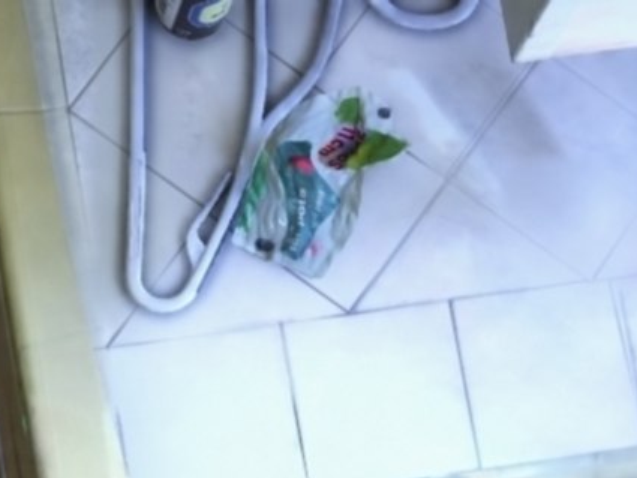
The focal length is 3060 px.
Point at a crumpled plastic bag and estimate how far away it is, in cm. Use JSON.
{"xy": [297, 212], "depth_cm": 187.7}
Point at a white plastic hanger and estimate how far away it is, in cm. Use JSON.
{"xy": [204, 256], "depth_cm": 188.6}
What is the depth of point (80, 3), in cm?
192.1
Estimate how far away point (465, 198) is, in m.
1.91
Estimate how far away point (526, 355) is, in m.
1.89
